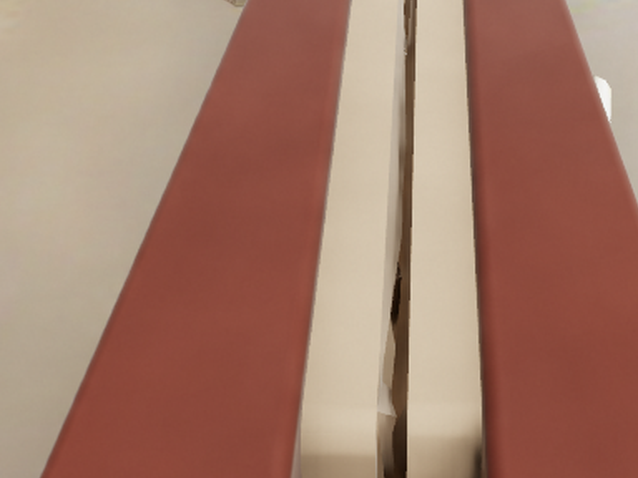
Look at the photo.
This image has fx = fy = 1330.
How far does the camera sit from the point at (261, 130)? 4.6cm
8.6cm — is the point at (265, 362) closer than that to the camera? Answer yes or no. yes
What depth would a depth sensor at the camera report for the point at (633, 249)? 3.9cm
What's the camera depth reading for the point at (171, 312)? 3.7cm
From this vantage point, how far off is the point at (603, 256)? 3.9cm
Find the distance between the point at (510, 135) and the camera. 4.5cm
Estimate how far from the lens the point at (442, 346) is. 3.7cm
